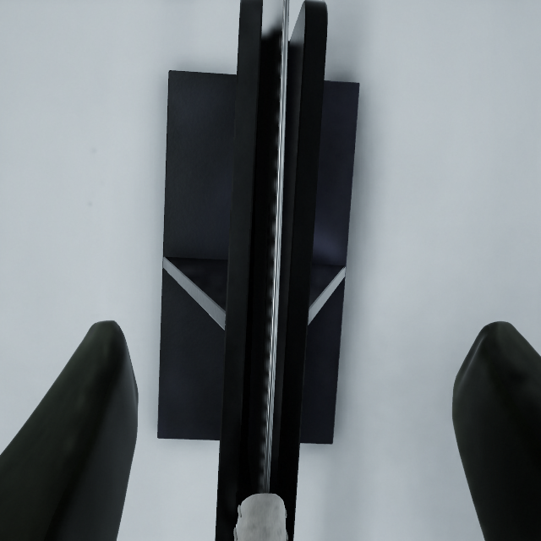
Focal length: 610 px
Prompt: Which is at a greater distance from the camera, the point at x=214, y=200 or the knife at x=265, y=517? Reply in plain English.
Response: Between the knife at x=265, y=517 and the point at x=214, y=200, the one that lies farther from the camera is the point at x=214, y=200.

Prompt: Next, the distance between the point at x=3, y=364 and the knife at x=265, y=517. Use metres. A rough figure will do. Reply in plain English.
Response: Between the point at x=3, y=364 and the knife at x=265, y=517, the distance is 0.18 metres.

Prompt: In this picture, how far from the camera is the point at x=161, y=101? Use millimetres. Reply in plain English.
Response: In this image, the depth of the point at x=161, y=101 is roughly 257 millimetres.

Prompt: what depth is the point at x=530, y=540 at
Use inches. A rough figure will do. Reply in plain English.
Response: Looking through the camera, the point at x=530, y=540 is about 3 inches away.

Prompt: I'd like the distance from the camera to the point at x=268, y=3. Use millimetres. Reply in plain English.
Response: The distance between the lens and the point at x=268, y=3 is 161 millimetres.

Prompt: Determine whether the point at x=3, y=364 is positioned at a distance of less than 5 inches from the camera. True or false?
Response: False.

